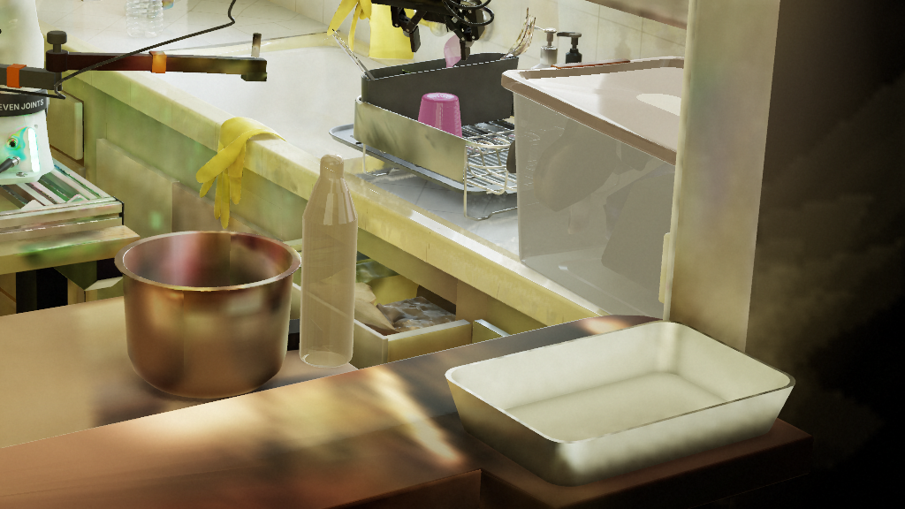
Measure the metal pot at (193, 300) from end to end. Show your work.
Real size ≈ 18.8 cm
Endpoints: (124, 314), (289, 314)
Size in pixels = 289 − 124 = 165 px
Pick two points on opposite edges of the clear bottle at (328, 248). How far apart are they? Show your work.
Real size ≈ 26.1 cm
Endpoints: (326, 367), (331, 153)
Size in pixels = √((331 − 326)² + (367 − 153)²) = 214 px
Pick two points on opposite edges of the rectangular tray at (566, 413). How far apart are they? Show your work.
Real size ≈ 31.4 cm
Endpoints: (474, 436), (774, 367)
Size in pixels = √((774 − 474)² + (436 − 367)²) = 308 px
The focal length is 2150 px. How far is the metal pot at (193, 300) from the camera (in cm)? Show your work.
Distance from the camera = focal length × real size ÷ size in pixels = 2150 × 18.8 ÷ 165 = 245.0 cm
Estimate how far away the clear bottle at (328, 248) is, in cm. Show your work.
Distance from the camera = focal length × real size ÷ size in pixels = 2150 × 26.1 ÷ 214 = 262.2 cm
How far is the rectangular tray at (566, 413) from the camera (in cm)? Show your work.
Distance from the camera = focal length × real size ÷ size in pixels = 2150 × 31.4 ÷ 308 = 219.2 cm
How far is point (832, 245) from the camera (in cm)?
219.4
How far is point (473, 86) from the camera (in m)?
3.459
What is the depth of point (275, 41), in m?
4.203
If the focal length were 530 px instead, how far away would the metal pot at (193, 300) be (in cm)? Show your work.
Distance from the camera = focal length × real size ÷ size in pixels = 530 × 18.8 ÷ 165 = 60.4 cm
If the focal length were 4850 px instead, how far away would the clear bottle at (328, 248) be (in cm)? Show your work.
Distance from the camera = focal length × real size ÷ size in pixels = 4850 × 26.1 ÷ 214 = 591.5 cm
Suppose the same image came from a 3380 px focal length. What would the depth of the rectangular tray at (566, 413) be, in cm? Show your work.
Distance from the camera = focal length × real size ÷ size in pixels = 3380 × 31.4 ÷ 308 = 344.6 cm
